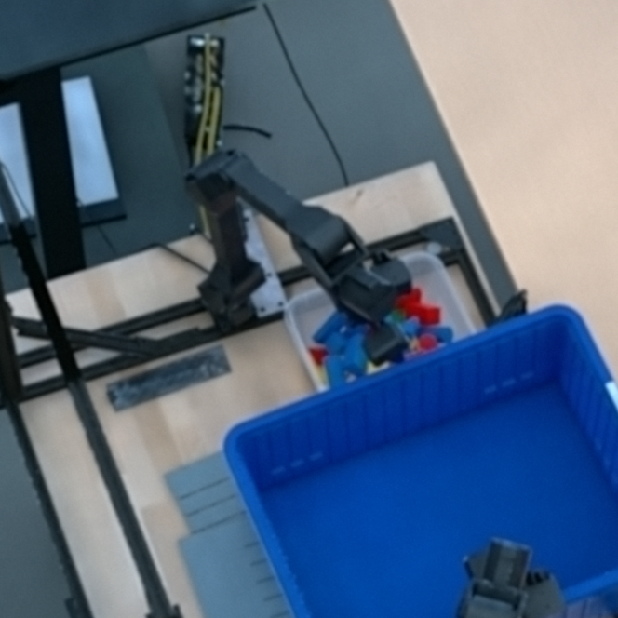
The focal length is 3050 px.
- what depth is the grey slotted divider seen at (x=236, y=615) at
- roughly 4.51 m
- Report the depth value at the dark rectangular strip seen at (x=144, y=386).
- roughly 4.68 m
- Depth estimate for pixel (x=512, y=438), please.
- roughly 4.63 m
